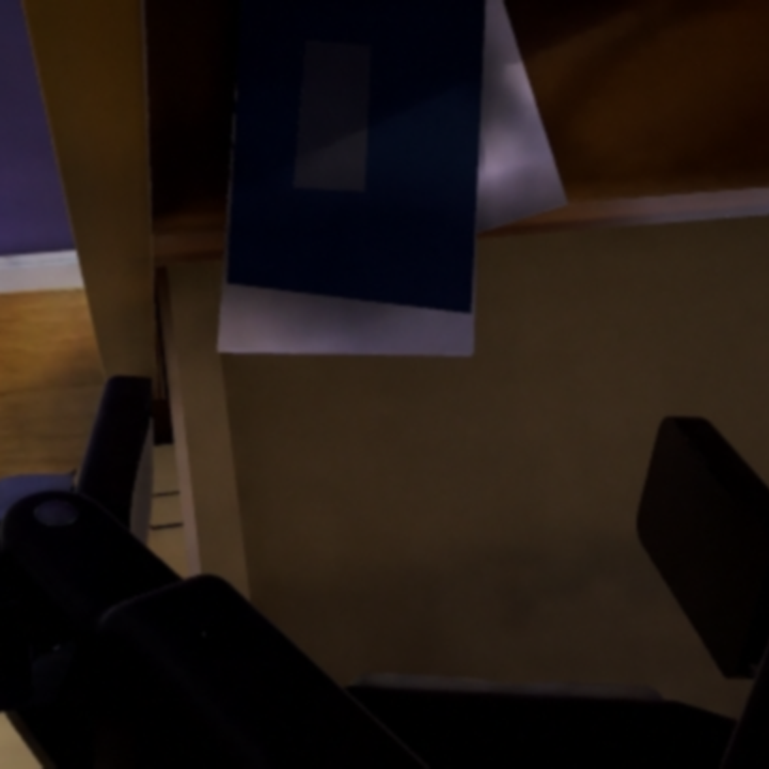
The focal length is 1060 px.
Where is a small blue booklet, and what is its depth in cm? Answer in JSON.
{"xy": [377, 250], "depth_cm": 21.9}
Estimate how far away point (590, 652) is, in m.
0.331
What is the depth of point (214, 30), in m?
0.231
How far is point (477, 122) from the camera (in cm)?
22.9
